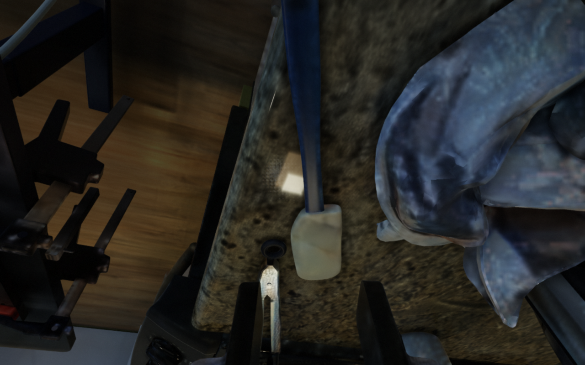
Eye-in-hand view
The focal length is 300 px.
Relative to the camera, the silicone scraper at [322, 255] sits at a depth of 265 mm.
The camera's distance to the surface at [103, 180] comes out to 1344 mm.
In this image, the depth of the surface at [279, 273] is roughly 302 mm.
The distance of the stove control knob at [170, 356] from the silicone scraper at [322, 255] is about 314 mm.
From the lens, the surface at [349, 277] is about 310 mm away.
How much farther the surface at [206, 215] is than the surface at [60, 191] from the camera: 230 mm.
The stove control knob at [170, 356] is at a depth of 426 mm.
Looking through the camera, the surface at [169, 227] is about 1575 mm away.
